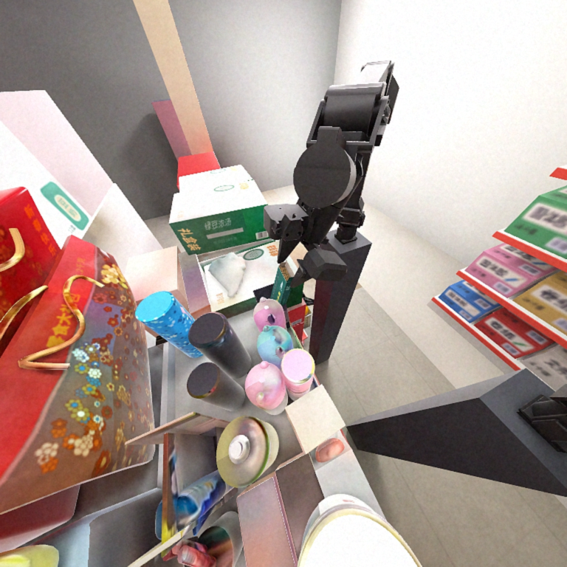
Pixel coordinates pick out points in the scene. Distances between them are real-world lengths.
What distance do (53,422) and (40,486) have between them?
0.164 feet

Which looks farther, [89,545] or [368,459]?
[368,459]

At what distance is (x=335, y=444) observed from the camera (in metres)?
0.273

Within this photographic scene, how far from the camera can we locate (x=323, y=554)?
163 mm

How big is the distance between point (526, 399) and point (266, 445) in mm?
508

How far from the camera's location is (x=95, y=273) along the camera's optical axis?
0.333 meters

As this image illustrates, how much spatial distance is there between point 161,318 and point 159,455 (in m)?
0.234

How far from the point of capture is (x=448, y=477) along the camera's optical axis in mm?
1178

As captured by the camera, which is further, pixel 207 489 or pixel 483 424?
pixel 483 424

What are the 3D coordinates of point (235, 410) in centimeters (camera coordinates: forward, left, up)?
(36.7, 9.7, -25.8)

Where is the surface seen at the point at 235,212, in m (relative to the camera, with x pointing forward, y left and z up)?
(0.542, 0.143, 0.212)

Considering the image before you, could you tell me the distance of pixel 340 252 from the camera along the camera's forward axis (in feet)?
2.163

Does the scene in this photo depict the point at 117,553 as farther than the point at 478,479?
No

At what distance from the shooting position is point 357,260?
0.726 m

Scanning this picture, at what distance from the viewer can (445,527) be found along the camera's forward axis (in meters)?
1.054

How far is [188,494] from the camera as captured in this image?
0.192 metres

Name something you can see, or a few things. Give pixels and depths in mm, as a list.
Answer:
- green white carton [189, 218]: 517 mm
- green spray can [238, 449]: 200 mm

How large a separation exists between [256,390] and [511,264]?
2.020m
